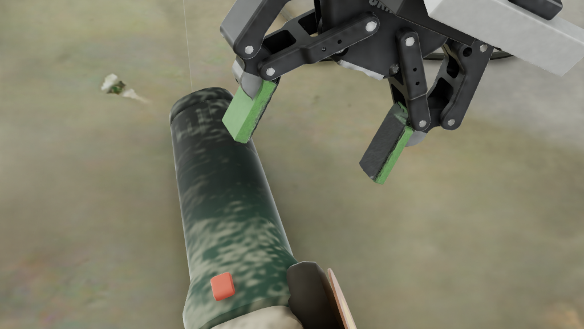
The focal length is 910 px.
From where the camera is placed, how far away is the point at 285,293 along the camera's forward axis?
49.4 centimetres

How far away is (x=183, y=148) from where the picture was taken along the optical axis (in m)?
0.606

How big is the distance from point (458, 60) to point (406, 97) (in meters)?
0.036

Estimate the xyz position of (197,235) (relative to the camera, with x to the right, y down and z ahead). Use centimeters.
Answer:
(-5.7, 4.3, 54.6)

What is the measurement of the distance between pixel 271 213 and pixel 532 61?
20.4cm

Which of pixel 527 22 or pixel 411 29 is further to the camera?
pixel 411 29

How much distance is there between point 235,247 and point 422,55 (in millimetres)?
153

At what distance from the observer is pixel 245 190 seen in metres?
0.561

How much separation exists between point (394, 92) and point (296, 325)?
147 mm

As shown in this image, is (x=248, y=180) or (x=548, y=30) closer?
(x=548, y=30)

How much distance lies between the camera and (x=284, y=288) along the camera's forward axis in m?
0.497

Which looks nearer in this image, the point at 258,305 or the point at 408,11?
the point at 408,11

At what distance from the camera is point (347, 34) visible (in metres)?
0.471

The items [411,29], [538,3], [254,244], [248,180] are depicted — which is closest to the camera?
[538,3]

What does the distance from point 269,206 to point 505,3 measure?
226 mm

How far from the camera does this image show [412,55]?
491mm

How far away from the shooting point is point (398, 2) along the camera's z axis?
43.5cm

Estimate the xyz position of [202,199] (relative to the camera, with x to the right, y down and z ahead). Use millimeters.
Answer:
(-56, 22, 564)

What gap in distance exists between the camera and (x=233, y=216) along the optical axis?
0.545 m

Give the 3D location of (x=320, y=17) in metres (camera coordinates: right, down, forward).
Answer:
(0.015, -0.079, 0.486)

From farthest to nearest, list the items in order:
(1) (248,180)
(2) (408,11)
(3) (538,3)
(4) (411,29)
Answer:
1. (1) (248,180)
2. (4) (411,29)
3. (2) (408,11)
4. (3) (538,3)

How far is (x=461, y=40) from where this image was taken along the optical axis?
1.494 ft

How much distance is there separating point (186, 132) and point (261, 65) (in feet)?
0.523
